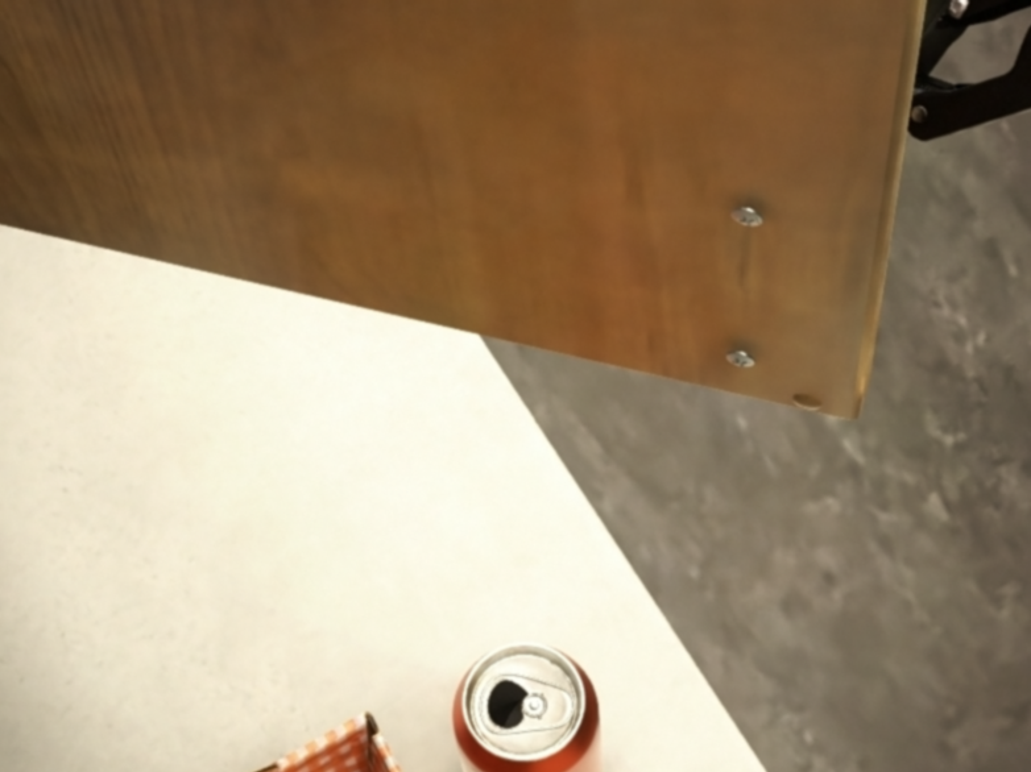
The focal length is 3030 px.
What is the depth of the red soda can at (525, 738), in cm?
134.7
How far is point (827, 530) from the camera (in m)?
2.405
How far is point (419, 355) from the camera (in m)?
1.530
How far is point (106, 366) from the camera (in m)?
1.534
